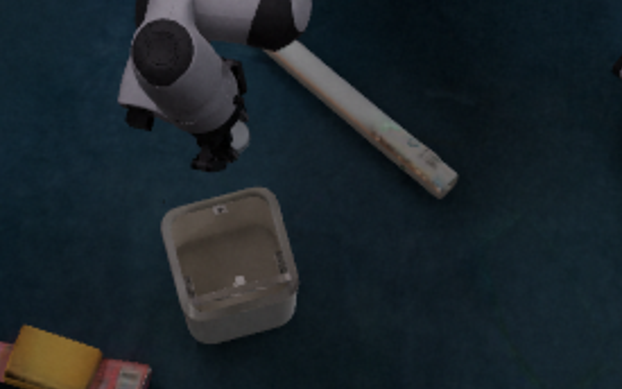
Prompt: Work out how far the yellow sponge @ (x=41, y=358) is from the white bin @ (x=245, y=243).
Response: 0.29 m

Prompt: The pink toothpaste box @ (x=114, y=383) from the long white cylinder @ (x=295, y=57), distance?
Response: 0.46 m

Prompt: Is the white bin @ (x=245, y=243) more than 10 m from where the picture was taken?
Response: no

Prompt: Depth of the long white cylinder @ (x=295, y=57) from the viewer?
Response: 4.51 m

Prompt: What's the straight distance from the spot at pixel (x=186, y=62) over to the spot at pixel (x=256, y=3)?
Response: 0.10 m

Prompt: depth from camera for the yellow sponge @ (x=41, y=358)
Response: 4.39 m

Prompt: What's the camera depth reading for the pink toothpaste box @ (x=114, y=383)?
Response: 4.41 m

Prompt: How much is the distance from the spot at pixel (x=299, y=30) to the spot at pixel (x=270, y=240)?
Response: 0.51 m

